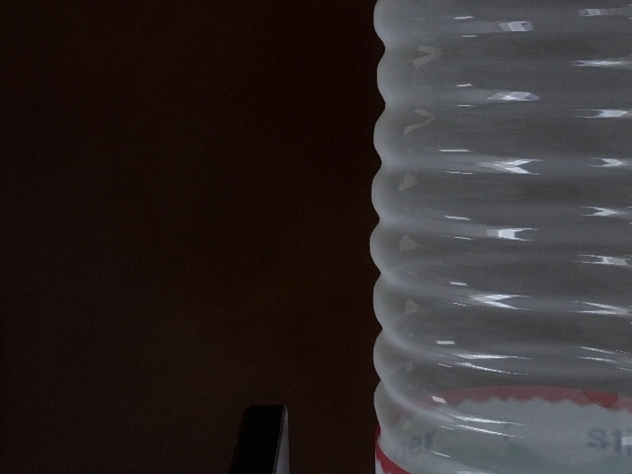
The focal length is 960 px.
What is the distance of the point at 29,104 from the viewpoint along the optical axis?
19.9cm

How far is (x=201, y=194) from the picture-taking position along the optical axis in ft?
0.657

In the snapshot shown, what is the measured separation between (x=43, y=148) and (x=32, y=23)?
0.084 ft

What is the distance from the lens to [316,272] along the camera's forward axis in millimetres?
202

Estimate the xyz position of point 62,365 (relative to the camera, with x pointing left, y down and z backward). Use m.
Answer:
(0.054, 0.028, -0.207)

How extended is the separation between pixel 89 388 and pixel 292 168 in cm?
6.4

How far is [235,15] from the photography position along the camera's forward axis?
0.195 m

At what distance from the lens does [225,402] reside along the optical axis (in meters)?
0.206

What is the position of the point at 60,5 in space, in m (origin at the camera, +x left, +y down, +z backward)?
(0.052, -0.047, -0.196)

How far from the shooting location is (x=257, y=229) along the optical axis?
0.201m

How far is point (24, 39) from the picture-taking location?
0.197 m

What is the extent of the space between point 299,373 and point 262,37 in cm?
7.1

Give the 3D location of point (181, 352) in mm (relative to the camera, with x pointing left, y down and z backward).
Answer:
(29, 25, -205)

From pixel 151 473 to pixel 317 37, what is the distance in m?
0.100

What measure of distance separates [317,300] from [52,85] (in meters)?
0.071

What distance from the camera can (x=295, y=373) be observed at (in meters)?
0.205

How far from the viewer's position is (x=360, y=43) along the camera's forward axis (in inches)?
7.66

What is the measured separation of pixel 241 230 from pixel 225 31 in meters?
0.041
